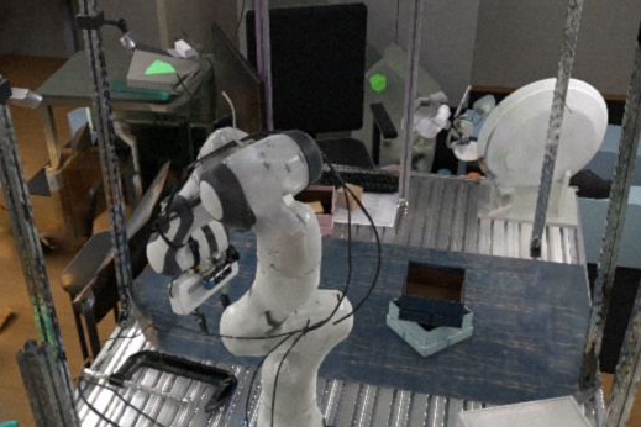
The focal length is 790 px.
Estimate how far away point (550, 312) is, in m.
2.036
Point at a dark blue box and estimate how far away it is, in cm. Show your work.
Position in the image: (424, 283)
Edges: (403, 285), (464, 294)
Apparent span = √((464 - 403)² + (294 - 285)²) = 62 px
Actual span ≈ 15.1 cm
Distance from the camera = focal length · actual span / apparent span = 790 · 15.1 / 62 = 192.4 cm
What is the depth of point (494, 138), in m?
2.265
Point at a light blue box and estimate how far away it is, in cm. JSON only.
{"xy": [431, 351], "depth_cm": 190.9}
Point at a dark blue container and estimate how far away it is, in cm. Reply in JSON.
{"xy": [445, 320], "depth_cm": 187.3}
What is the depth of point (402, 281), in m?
2.170
